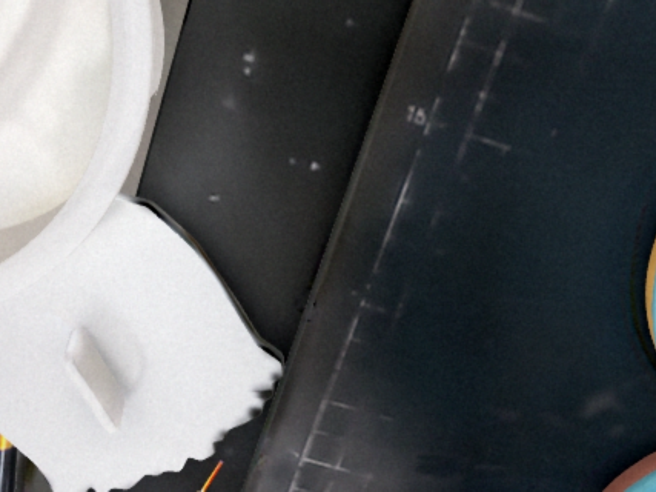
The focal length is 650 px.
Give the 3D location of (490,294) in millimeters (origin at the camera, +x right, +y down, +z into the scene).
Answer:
(44, 13, 176)

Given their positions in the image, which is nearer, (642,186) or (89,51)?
(89,51)

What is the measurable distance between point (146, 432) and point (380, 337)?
0.071 metres

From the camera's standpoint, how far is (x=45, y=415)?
7.10 inches

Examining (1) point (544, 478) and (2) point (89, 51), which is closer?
(2) point (89, 51)

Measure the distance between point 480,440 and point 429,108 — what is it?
9.6 cm

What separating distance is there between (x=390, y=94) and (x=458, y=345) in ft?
0.231

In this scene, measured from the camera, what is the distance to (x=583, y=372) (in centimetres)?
18.3

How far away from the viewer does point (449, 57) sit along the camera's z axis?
0.157 m

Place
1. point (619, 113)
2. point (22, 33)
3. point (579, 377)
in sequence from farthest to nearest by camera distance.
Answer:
point (579, 377), point (619, 113), point (22, 33)

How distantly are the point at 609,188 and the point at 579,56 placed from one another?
0.113ft

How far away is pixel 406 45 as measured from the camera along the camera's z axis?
0.512ft

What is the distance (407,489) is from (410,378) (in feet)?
0.120

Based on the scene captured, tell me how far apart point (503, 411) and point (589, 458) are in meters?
0.031

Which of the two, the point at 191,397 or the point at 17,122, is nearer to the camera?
the point at 17,122

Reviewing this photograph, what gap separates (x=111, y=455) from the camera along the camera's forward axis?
18.5cm

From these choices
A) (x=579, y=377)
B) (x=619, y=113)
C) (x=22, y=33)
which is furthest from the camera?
(x=579, y=377)

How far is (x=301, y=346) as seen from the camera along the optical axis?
17.9cm

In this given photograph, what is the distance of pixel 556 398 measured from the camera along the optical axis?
0.609 feet

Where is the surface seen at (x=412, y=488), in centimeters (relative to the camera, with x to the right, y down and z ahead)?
(2.5, 7.2, 19.3)

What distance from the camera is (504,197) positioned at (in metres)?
0.168

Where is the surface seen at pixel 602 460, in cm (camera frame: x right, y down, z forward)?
(8.1, 6.3, 19.2)

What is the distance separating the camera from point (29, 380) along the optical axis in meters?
0.177
